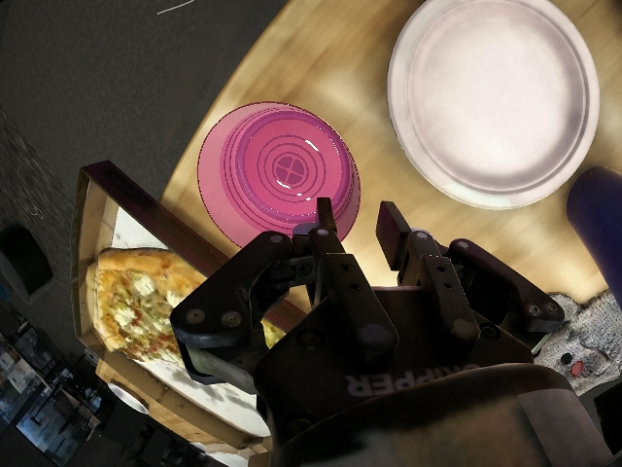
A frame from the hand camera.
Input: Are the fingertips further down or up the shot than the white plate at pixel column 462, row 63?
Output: The fingertips are further down in the shot.
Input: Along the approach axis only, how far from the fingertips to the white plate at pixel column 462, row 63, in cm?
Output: About 3.6cm along the axis.
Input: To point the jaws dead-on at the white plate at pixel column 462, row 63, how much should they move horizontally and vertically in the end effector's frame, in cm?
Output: Jog 7.4cm right and 9.0cm up.
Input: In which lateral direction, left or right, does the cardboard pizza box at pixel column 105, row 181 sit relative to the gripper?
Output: Easy: left.
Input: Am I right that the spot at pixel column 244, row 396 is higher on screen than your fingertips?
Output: No.
